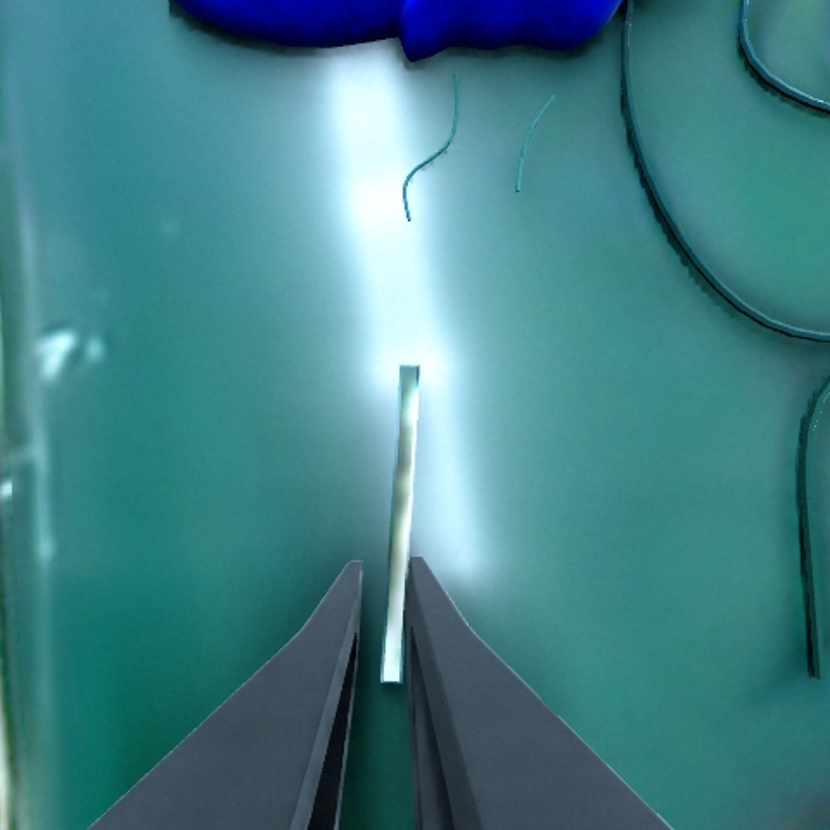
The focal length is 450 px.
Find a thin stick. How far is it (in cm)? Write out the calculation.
Location: (398, 514)
Edges: (391, 682), (410, 365)
Size in the image = √((410 - 391)² + (682 - 365)²) = 318 px
Physical size ≈ 7.7 cm
Depth = focal length × physical size / size in the image = 450 × 7.7 / 318 = 10.9 cm
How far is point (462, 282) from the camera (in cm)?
12.3
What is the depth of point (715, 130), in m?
0.128
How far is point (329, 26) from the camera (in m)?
0.123
